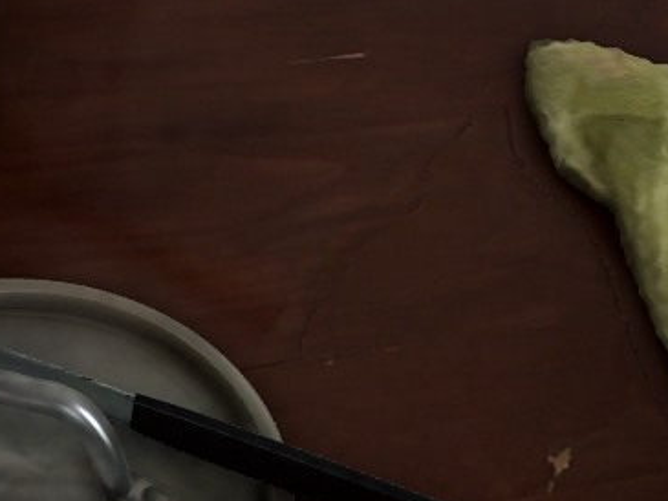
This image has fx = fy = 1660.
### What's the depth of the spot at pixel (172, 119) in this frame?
Close to 73.8 centimetres.

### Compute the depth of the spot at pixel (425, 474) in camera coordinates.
It's 61.7 centimetres away.

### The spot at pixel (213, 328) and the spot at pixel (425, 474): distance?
~10.3 centimetres

